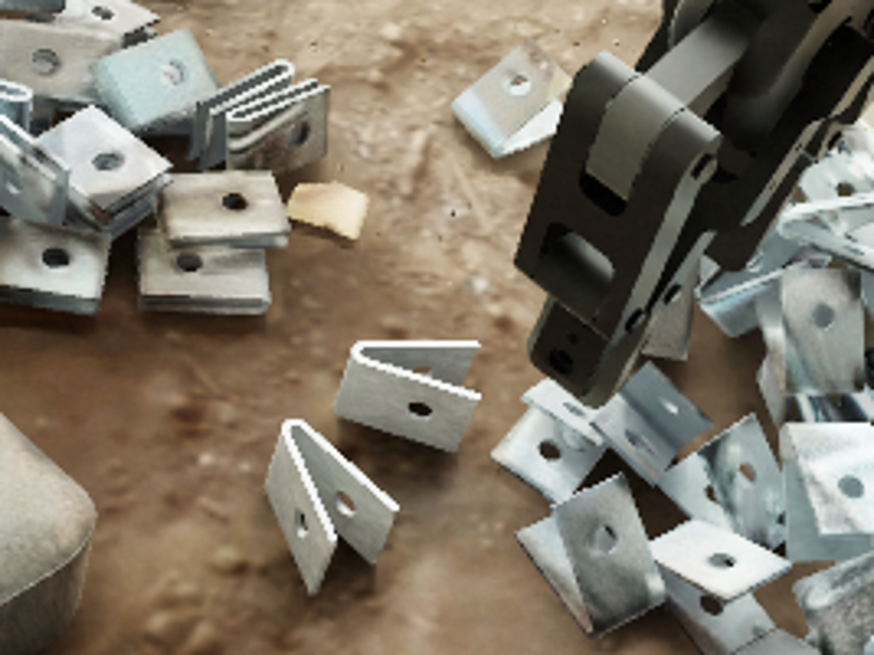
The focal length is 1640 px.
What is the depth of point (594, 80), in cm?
26.8
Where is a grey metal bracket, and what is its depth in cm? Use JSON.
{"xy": [292, 492], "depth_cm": 47.8}
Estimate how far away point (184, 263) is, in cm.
54.7
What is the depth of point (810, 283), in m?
0.552
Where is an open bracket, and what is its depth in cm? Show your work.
Location: (610, 574)
Edges: (566, 501), (626, 622)
Size in pixels = √((626 - 566)² + (622 - 501)²) = 135 px
Physical size ≈ 4.1 cm
Depth = focal length × physical size / size in pixels = 1640 × 4.1 / 135 = 49.8 cm
